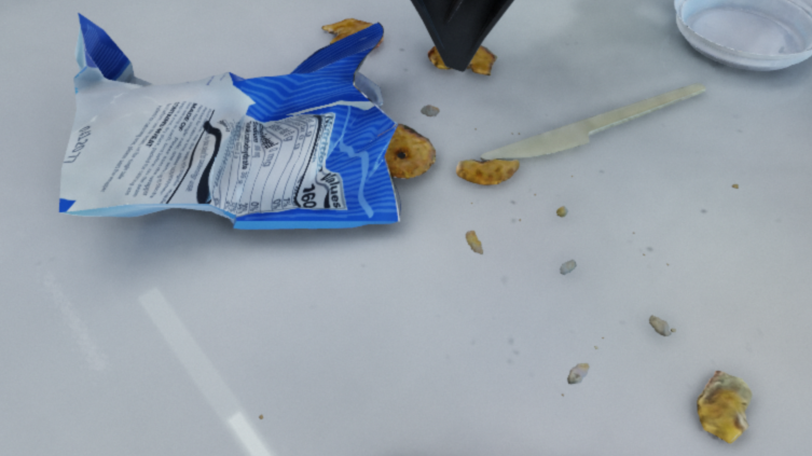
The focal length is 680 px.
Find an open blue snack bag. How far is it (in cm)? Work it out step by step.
Pixel: (251, 135)
Edge pixels: (74, 118), (396, 128)
Size in the image = √((396 - 74)² + (128 - 118)²) = 322 px
True size ≈ 15.3 cm
Distance = focal length · true size / size in the image = 680 · 15.3 / 322 = 32.3 cm
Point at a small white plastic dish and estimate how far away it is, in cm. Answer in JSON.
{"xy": [795, 28], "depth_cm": 45.1}
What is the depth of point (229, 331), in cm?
29.8
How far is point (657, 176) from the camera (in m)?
0.360
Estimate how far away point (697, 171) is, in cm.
36.1
